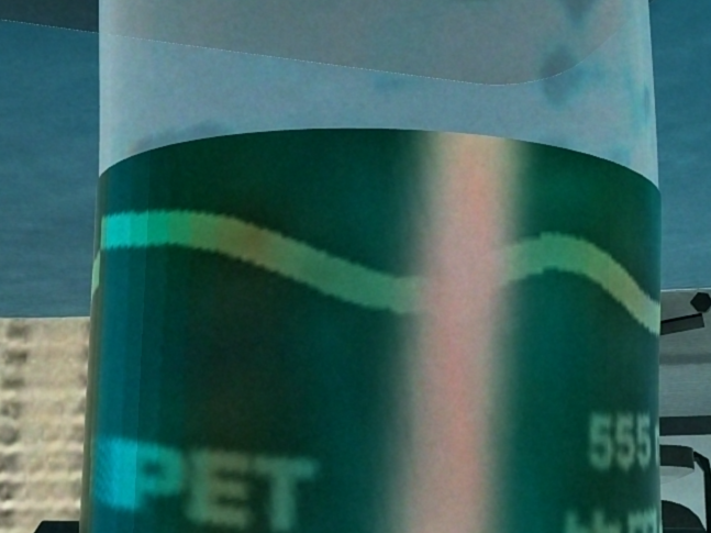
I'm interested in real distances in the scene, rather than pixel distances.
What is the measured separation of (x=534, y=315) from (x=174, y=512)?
37mm

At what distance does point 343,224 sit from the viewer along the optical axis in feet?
0.373

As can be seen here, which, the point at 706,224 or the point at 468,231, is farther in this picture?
the point at 706,224

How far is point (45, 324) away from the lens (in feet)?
1.900

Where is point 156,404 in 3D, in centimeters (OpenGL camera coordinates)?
(-1.9, -1.3, -11.8)

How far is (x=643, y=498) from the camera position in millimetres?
124

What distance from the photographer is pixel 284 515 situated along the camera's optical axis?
0.362 feet

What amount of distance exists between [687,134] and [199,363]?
262 millimetres

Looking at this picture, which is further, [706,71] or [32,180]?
[32,180]

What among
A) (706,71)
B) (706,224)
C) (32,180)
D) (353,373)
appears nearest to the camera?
(353,373)

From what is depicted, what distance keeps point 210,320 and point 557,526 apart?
0.119ft

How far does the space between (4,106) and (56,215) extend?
0.090 meters

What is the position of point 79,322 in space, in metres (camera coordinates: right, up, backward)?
(-0.126, -0.026, -0.577)

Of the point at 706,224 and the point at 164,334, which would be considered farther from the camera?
the point at 706,224

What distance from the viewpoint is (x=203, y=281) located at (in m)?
0.117

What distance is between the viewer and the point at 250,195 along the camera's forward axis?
116mm

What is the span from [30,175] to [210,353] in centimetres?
27.5

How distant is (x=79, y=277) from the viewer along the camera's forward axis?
48.3 cm

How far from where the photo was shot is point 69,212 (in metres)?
0.409

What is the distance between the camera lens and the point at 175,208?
4.75 inches

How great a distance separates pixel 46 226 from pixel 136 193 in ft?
1.012

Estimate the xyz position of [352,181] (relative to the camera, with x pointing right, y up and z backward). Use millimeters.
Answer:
(0, 8, -114)

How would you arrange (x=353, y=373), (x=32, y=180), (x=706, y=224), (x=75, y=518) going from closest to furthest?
(x=353, y=373)
(x=32, y=180)
(x=706, y=224)
(x=75, y=518)
